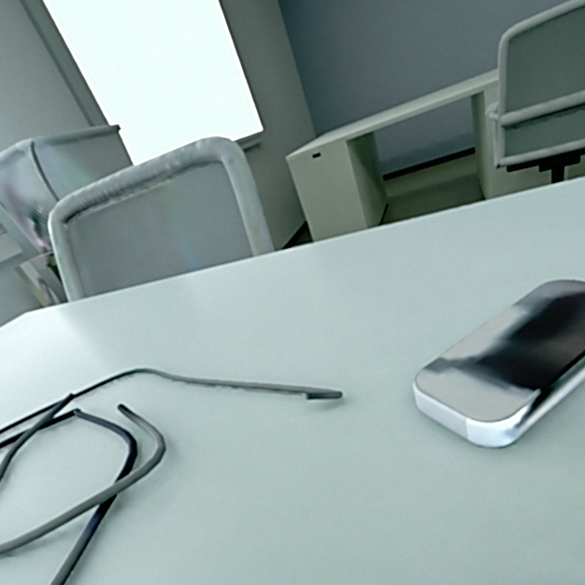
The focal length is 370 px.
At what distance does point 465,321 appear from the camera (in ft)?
0.788

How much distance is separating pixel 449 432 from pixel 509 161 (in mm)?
2004

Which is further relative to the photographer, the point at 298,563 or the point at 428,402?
the point at 428,402

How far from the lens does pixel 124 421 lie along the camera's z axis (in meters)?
0.271

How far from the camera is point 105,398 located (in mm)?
318

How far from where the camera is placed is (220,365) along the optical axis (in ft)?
0.985

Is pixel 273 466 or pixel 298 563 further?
pixel 273 466

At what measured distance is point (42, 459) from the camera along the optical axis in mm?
263

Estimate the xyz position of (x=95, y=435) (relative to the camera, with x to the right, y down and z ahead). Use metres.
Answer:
(-0.146, 0.110, 0.267)

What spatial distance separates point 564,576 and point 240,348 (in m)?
0.258

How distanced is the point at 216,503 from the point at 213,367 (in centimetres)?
14.0

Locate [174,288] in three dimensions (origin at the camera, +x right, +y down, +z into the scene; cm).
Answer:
(-17.3, 0.3, 56.8)

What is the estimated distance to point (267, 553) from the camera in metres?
0.136

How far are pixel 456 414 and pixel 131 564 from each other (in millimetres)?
164

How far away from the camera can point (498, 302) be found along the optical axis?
247 mm

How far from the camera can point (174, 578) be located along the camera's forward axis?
140 mm

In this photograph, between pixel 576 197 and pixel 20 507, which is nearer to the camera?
pixel 20 507

